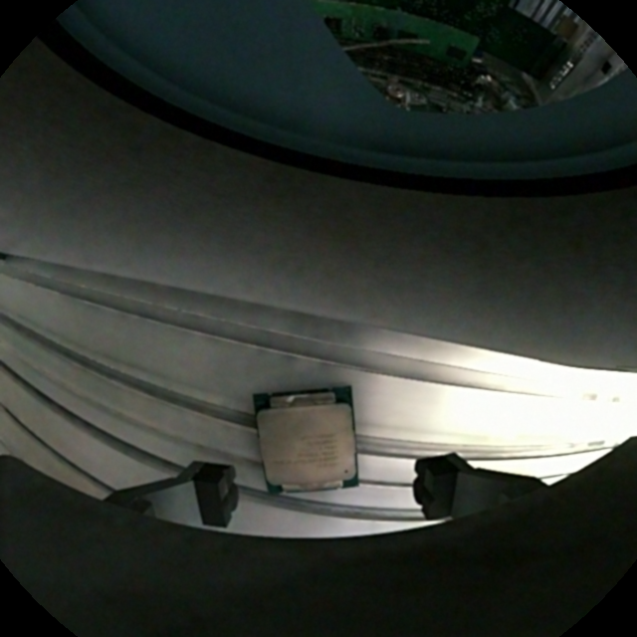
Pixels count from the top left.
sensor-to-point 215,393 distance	120 mm.
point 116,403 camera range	119 mm.
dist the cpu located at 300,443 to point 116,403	104 mm.
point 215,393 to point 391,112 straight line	129 mm.
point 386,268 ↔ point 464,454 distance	146 mm.
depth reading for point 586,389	130 mm.
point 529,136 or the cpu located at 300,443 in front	Point 529,136.
